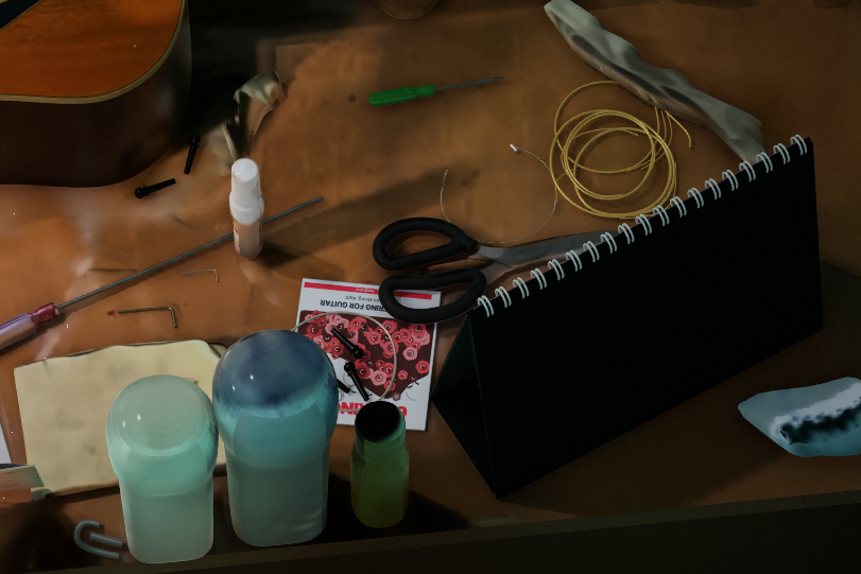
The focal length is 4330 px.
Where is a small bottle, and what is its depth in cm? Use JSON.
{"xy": [385, 501], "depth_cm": 276.1}
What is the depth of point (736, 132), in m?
2.919
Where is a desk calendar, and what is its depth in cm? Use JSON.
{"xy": [693, 322], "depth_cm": 278.5}
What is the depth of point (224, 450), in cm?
281.6
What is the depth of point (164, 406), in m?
2.644
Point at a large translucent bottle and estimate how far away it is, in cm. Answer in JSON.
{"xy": [287, 440], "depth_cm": 264.4}
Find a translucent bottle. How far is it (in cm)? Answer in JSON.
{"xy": [175, 439], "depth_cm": 263.8}
